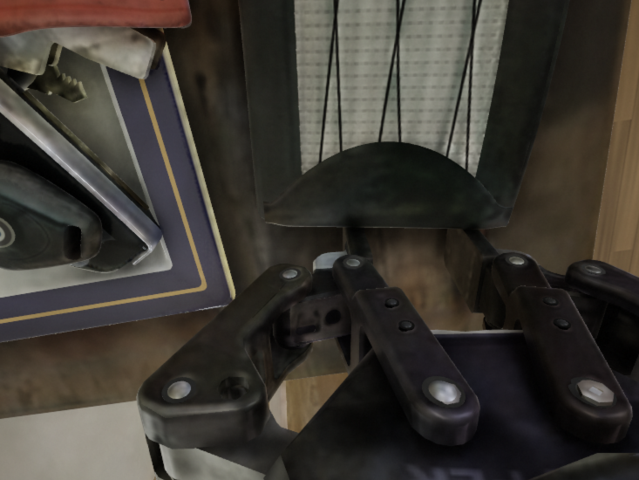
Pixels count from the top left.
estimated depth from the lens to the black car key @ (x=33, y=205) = 11.4cm
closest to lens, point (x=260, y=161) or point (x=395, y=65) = point (x=395, y=65)
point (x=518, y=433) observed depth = 7.2cm
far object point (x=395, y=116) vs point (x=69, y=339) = point (x=69, y=339)
